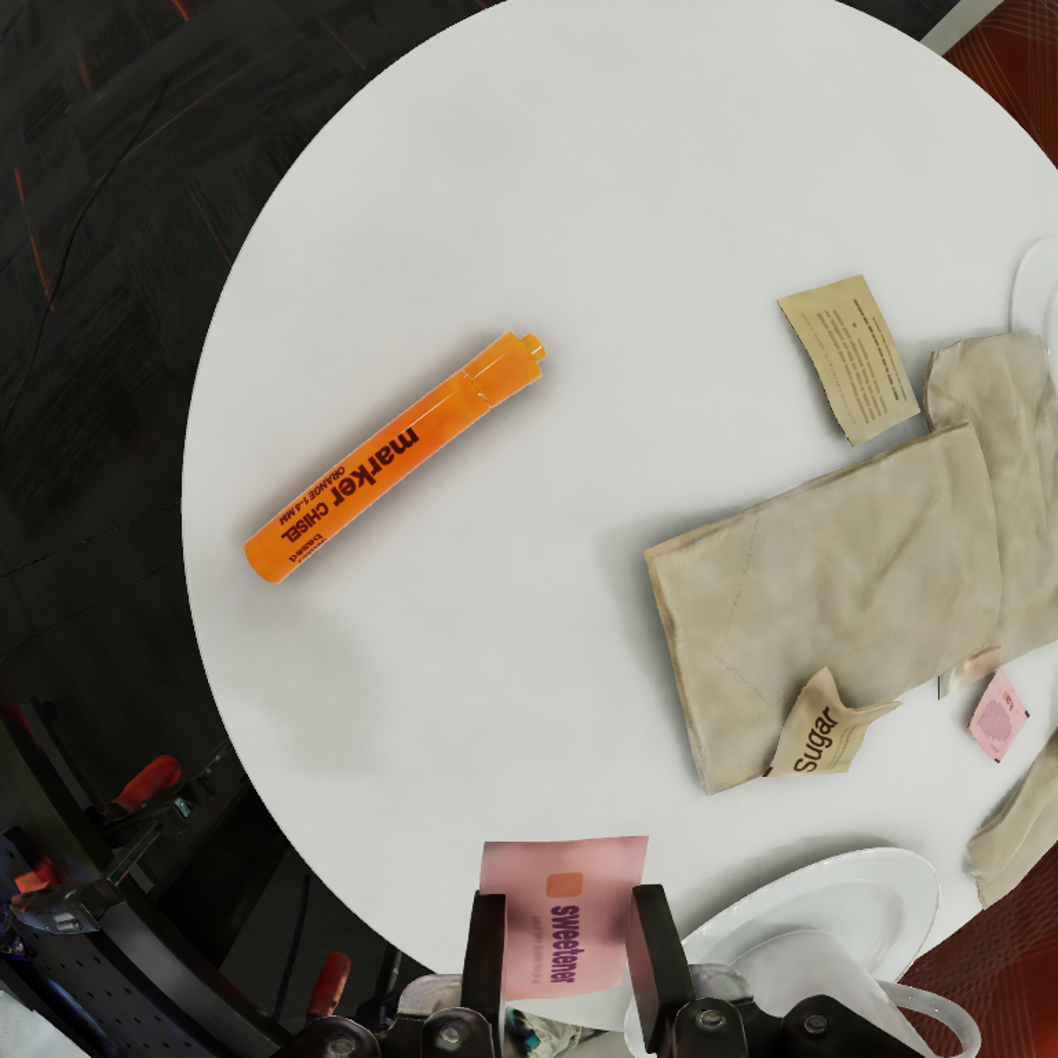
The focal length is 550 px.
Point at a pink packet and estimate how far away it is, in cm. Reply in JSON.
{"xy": [575, 894], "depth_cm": 10.5}
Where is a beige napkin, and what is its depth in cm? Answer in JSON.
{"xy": [918, 548], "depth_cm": 18.7}
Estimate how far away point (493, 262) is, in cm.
18.0
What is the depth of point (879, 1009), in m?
0.14
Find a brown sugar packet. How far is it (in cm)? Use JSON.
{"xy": [823, 718], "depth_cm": 18.7}
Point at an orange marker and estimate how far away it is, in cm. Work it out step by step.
Position in the image: (316, 524)
Edge pixels: (347, 456), (380, 496)
Apparent size = sqrt((380 - 347)^2 + (496 - 456)^2) = 52 px
Physical size ≈ 1.7 cm
Depth = focal length * physical size / apparent size = 550 * 1.7 / 52 = 18.0 cm
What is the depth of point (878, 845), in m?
0.21
